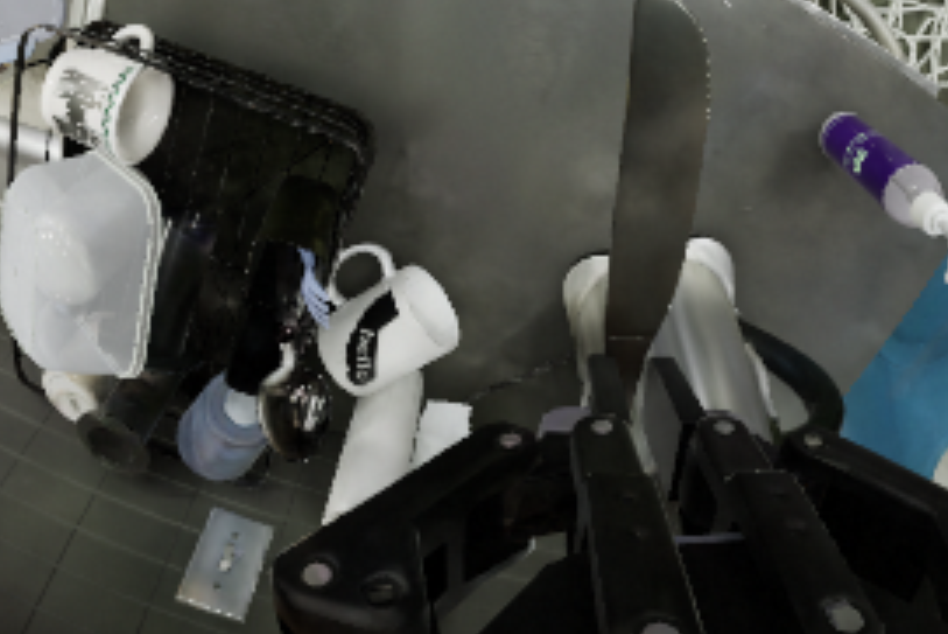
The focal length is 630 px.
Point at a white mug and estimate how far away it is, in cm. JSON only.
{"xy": [362, 352], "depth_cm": 54.5}
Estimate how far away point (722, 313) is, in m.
0.514
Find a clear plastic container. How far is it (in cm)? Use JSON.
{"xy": [89, 292], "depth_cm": 38.7}
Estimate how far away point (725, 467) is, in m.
0.108
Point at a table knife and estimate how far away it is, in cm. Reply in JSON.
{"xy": [655, 260], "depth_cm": 14.1}
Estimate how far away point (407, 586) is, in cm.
7.8
